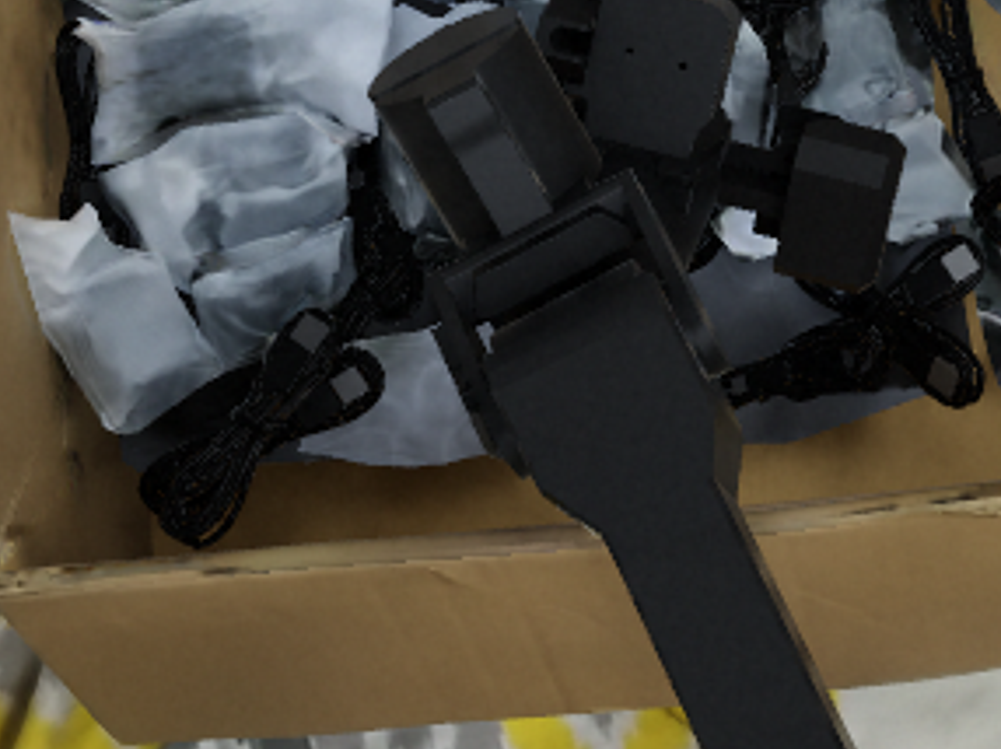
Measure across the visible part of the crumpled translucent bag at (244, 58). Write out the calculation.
Real size: about 11.1 cm
Opposite edges: (98, 69), (387, 48)
Apparent size = sqrt((387 - 98)^2 + (69 - 48)^2) = 290 px
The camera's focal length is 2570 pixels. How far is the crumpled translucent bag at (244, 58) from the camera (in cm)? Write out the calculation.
Distance from the camera = focal length * real size / apparent size = 2570 * 11.1 / 290 = 98.4 cm
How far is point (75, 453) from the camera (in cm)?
101.3
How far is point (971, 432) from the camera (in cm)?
107.8
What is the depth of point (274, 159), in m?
1.02
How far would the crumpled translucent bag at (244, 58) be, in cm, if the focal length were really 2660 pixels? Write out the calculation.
Distance from the camera = focal length * real size / apparent size = 2660 * 11.1 / 290 = 101.8 cm
